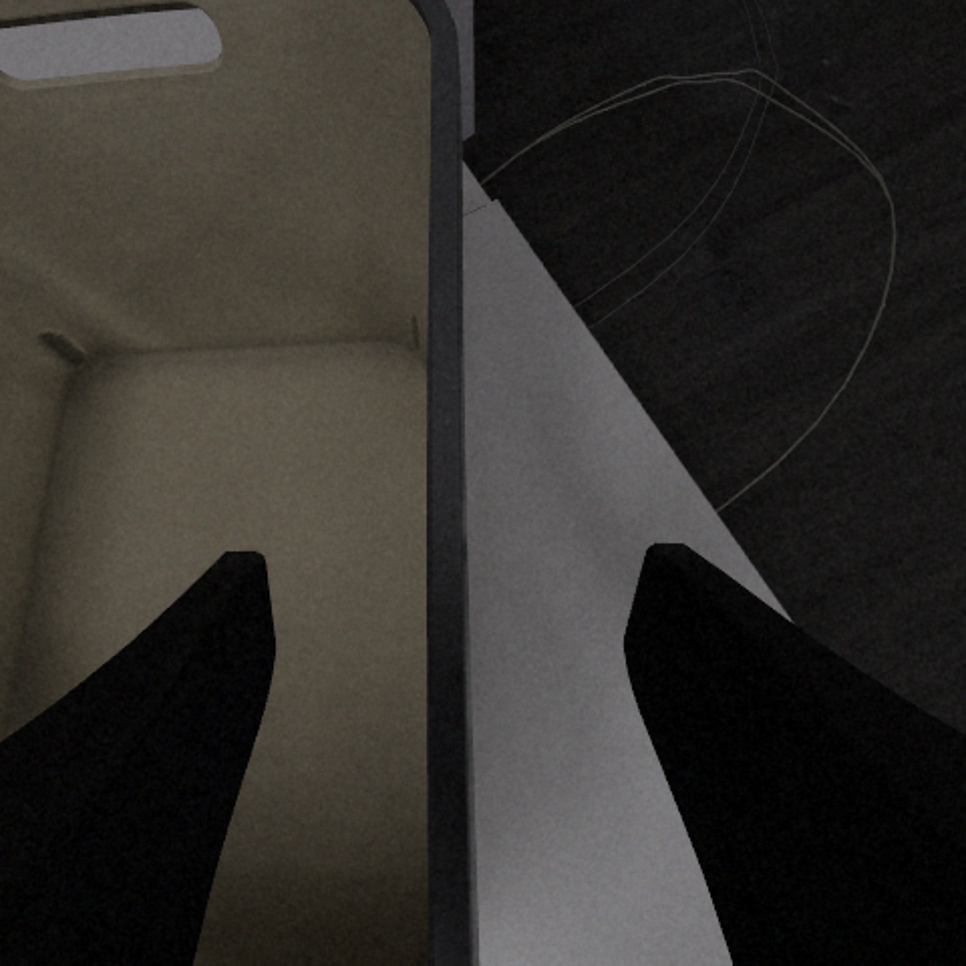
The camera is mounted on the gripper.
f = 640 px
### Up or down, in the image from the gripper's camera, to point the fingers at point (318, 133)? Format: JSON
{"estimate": "up"}

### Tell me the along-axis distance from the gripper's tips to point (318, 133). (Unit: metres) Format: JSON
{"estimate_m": 0.202}

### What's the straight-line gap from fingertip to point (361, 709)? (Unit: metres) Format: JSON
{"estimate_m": 0.235}

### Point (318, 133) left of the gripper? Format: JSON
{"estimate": true}

